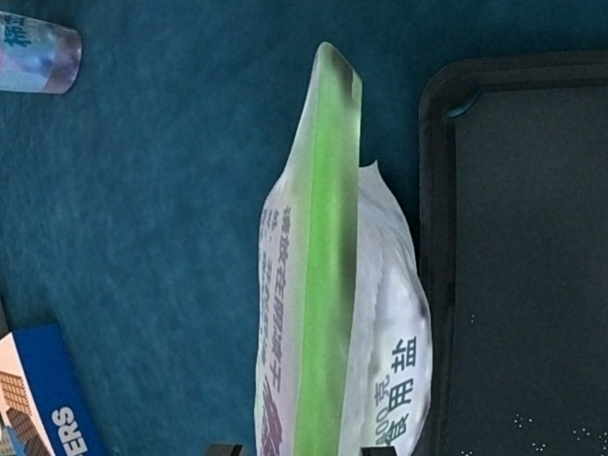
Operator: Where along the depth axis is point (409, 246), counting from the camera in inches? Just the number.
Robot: 7.1
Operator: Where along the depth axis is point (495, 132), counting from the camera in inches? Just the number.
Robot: 6.5
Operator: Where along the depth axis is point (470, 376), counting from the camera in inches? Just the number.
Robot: 7.0
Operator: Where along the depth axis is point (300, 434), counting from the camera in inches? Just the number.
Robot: 2.7
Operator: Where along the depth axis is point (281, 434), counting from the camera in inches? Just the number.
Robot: 3.3
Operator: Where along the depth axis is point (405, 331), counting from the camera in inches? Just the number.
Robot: 5.2
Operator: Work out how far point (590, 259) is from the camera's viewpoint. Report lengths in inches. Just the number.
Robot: 5.9
